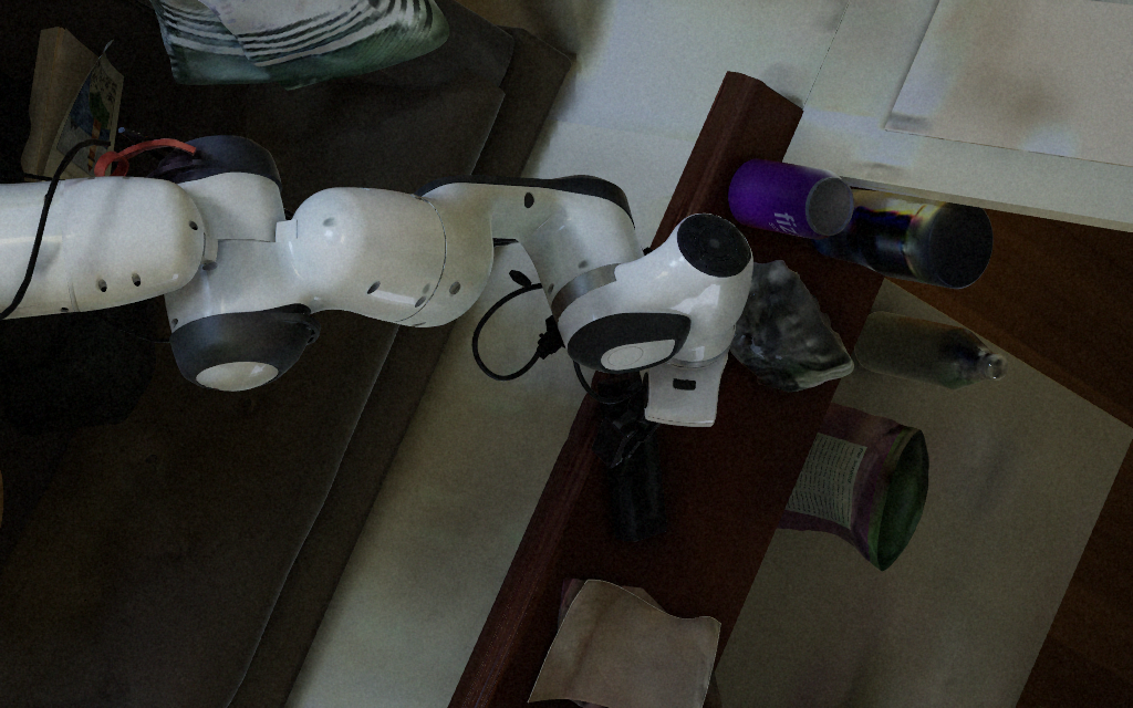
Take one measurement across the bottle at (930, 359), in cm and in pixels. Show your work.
Real size ≈ 6.4 cm
Edges: (925, 383), (939, 323)
Size in the image = √((939 - 925)² + (383 - 323)²) = 62 px
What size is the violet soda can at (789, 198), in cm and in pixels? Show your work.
Real size ≈ 12.6 cm
Edges: (729, 188), (853, 210)
Size in the image = √((853 - 729)² + (210 - 188)²) = 126 px
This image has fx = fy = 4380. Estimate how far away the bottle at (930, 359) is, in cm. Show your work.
Depth = focal length · real size / size in the image = 4380 · 6.4 / 62 = 452.1 cm
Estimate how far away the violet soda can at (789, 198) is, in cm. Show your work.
Depth = focal length · real size / size in the image = 4380 · 12.6 / 126 = 438.0 cm
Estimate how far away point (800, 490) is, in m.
4.448
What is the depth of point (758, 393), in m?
4.284
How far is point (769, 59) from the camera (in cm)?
434.1
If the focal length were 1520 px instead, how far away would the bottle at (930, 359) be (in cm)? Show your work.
Depth = focal length · real size / size in the image = 1520 · 6.4 / 62 = 156.9 cm
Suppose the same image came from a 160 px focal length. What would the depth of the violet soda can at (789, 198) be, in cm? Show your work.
Depth = focal length · real size / size in the image = 160 · 12.6 / 126 = 16.0 cm
